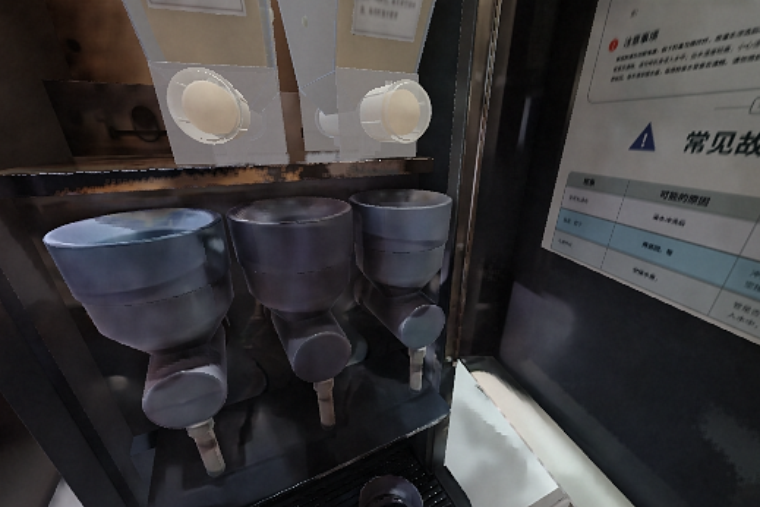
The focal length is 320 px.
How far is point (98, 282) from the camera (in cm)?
15.3
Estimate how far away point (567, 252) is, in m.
0.219
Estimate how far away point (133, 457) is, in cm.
25.9
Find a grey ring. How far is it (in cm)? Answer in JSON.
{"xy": [380, 493], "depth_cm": 36.1}
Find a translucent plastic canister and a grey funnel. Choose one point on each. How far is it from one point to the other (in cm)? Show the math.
Translucent plastic canister: at (233, 46), depth: about 18.7 cm
Grey funnel: at (297, 286), depth: about 20.2 cm
Difference in the image plane: about 14.6 cm
Depth difference = 20.2 - 18.7 = 1.5 cm
Distance = sqrt(difference in the image plane^2 + depth difference^2) = sqrt(14.6^2 + 1.5^2) = 14.7 cm
